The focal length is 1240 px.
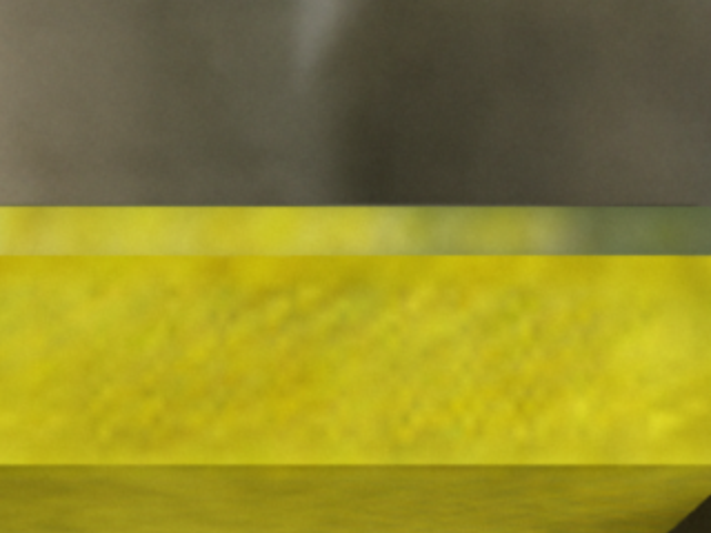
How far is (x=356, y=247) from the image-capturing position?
8.5cm

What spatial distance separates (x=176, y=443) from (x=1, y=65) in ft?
0.292

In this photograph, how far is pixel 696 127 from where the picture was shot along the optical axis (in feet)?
0.529

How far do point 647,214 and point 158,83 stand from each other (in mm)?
85

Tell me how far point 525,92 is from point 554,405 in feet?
0.274

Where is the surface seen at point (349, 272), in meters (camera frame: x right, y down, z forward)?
(0.000, 0.000, 0.084)

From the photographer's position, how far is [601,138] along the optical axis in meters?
0.162

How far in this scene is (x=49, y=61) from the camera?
6.03 inches

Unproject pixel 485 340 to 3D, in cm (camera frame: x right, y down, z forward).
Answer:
(0.9, 0.5, 8.2)

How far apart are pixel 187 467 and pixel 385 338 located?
0.61 inches

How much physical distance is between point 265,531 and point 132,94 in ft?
0.257

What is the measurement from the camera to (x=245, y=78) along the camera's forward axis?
0.510 feet

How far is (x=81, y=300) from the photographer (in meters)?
0.083

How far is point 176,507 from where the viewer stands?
8.7cm

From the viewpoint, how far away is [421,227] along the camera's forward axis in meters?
0.086

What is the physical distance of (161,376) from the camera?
0.264ft

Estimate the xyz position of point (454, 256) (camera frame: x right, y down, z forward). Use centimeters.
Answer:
(0.7, -0.1, 8.5)
